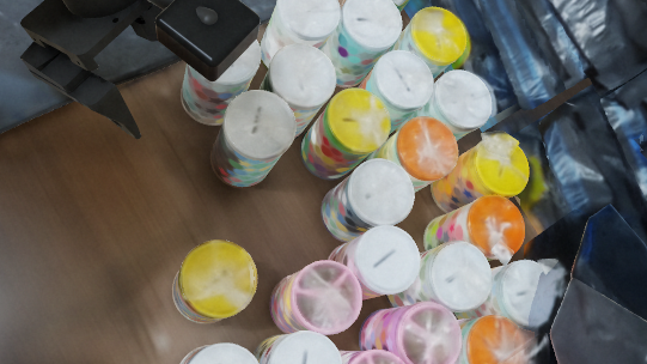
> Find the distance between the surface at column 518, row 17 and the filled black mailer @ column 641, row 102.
14.3 cm.
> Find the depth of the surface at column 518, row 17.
60.7 cm.
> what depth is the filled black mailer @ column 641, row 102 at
54.0 cm.
